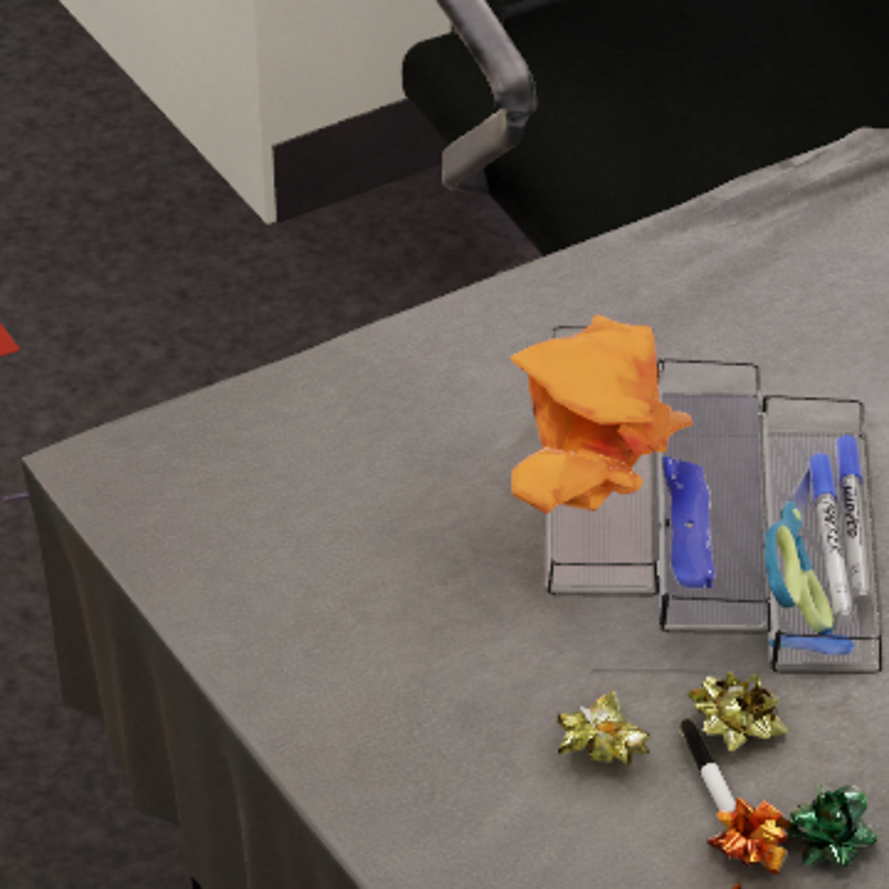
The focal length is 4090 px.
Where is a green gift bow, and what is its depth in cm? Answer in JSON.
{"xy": [843, 808], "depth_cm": 266.9}
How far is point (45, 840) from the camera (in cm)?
366.2
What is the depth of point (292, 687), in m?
2.781
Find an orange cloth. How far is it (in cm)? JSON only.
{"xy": [618, 418], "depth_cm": 281.0}
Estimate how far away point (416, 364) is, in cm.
304.6
